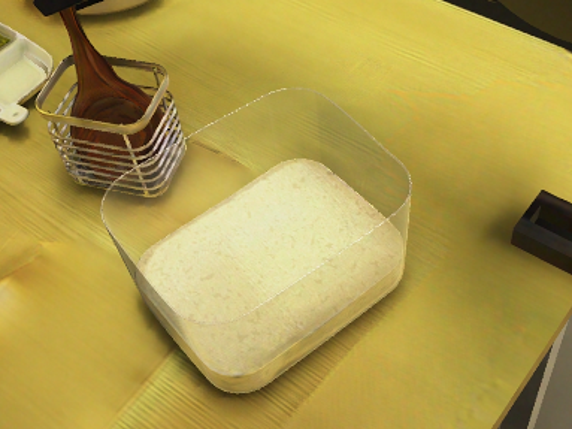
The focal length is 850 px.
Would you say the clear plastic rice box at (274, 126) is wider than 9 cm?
Yes

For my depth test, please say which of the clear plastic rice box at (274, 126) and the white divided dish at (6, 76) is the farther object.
The more distant is the white divided dish.

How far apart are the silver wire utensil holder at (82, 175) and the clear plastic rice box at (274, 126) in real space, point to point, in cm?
Best guess: 19.3 cm.

